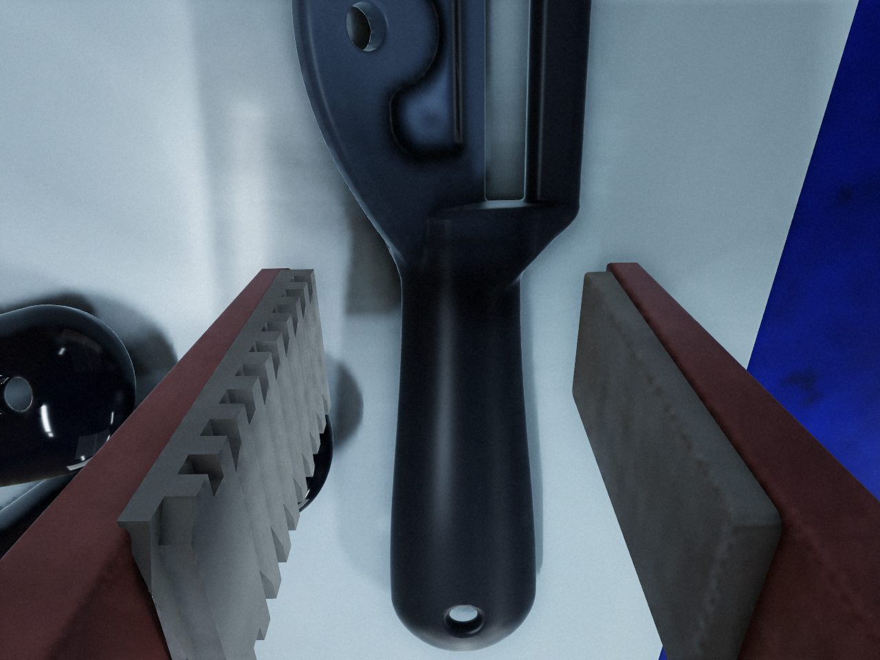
**What tool-frame translation puts the tip on the surface at column 706, row 113, in centimeters?**
3.7 centimeters right, 2.4 centimeters up and 2.3 centimeters forward

**Gripper needs to face the surface at column 100, row 67. What's the shift across and up/down, in centimeters?**
4.9 centimeters left and 3.1 centimeters up

**Calculate the end-effector-frame translation, excluding approach, that aligns the gripper with the surface at column 276, row 45. (in centimeters)**
2.4 centimeters left and 3.3 centimeters up

